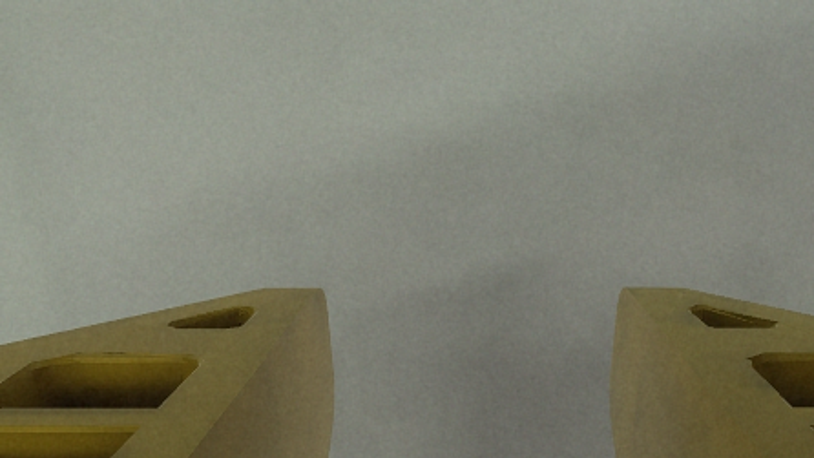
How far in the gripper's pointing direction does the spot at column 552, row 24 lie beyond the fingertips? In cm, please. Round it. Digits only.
10

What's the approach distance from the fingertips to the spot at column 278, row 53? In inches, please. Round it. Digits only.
4

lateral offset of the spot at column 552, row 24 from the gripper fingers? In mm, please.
right by 15

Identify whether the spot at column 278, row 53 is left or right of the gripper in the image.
left

